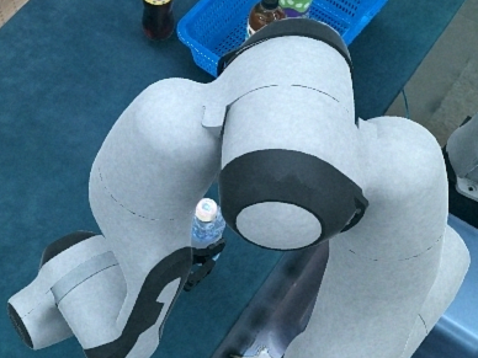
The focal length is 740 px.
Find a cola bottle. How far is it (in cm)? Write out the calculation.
Pixel: (159, 27)
Endpoints: (142, 14), (173, 14)
Span in the image = 173 − 142 = 31 px
Physical span ≈ 5.8 cm
Distance from the camera = focal length × physical span ÷ span in the image = 740 × 5.8 ÷ 31 = 138.5 cm
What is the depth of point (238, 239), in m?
1.28
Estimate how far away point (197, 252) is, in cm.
110.0
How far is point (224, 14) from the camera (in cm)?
144.7
